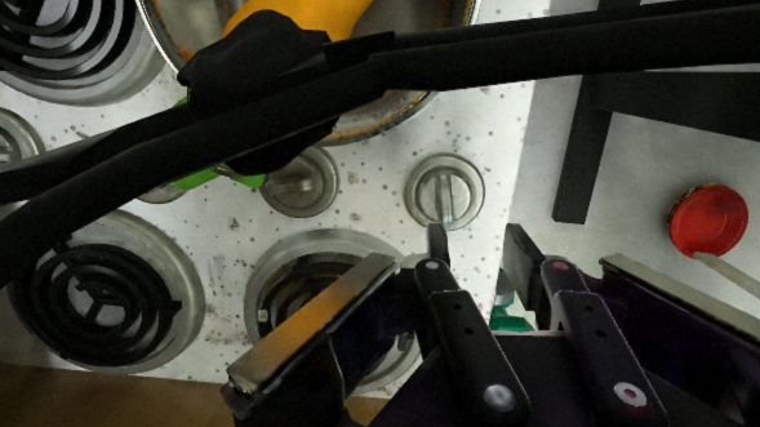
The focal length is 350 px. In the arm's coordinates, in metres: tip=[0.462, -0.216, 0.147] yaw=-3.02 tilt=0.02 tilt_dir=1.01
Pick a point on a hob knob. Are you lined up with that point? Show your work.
Hob knob: at (440, 192)
Where the gripper would land: (459, 199)
Gap right in the image ≈ -0.013 m
Gap up in the image ≈ 0.008 m
Image right, in the arm's axes = (cos(yaw), sin(yaw)) = (cos(-3.02), sin(-3.02)) = (-0.993, -0.121)
Image up, in the arm's axes = (-sin(yaw), cos(yaw)) = (0.121, -0.993)
Move = gap right * image right + gap up * image up = -0.013 * (-0.993, -0.121) + 0.008 * (0.121, -0.993) = (0.014, -0.006) m
Target = tip + move = (0.462, -0.216) + (0.014, -0.006) = (0.476, -0.222) m
Length of the move = sqrt(0.014^2 + (-0.006)^2) = 0.015 m
Lined up (within 0.02 m)? 0.015 < 0.02, so yes
